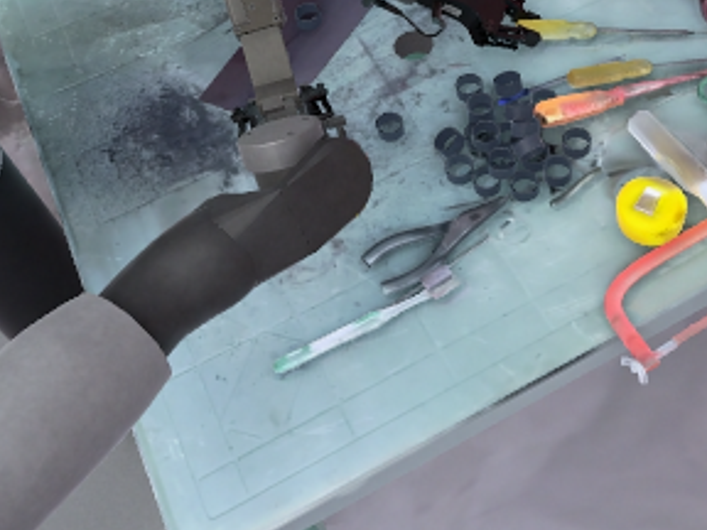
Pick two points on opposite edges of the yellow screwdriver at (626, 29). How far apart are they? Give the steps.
Physical span ≈ 16.8 cm
Edges: (535, 29), (687, 29)
Span in the image = 687 - 535 = 152 px
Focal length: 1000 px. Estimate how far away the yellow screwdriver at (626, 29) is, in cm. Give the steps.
Distance = focal length × physical span / span in the image = 1000 × 16.8 / 152 = 110.5 cm
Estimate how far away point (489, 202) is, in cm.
99.5
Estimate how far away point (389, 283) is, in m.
0.949
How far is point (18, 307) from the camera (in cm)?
112.5
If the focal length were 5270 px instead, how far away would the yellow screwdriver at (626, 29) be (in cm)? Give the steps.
Distance = focal length × physical span / span in the image = 5270 × 16.8 / 152 = 582.5 cm
